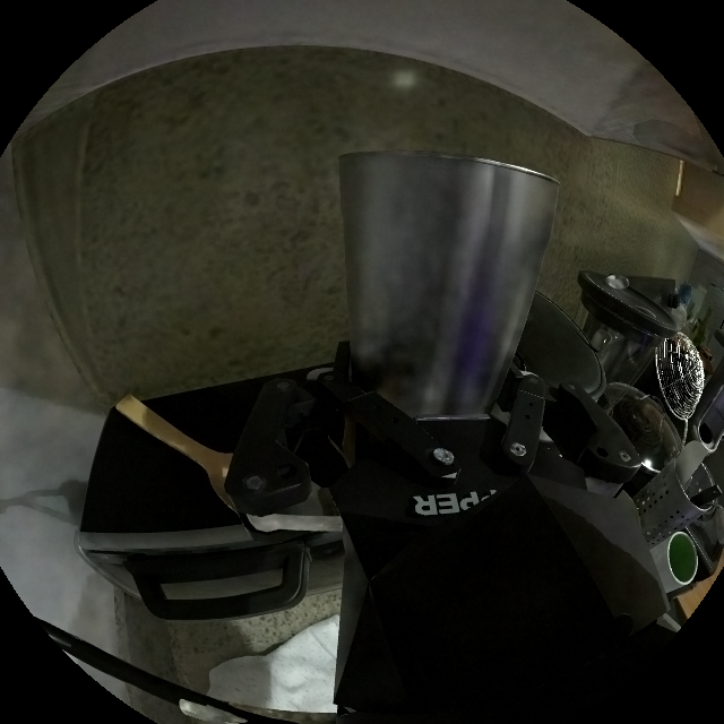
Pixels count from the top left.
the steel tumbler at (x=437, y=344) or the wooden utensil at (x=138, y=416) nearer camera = steel tumbler
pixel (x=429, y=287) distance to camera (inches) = 3
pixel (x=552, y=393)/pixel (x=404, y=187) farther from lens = pixel (x=552, y=393)
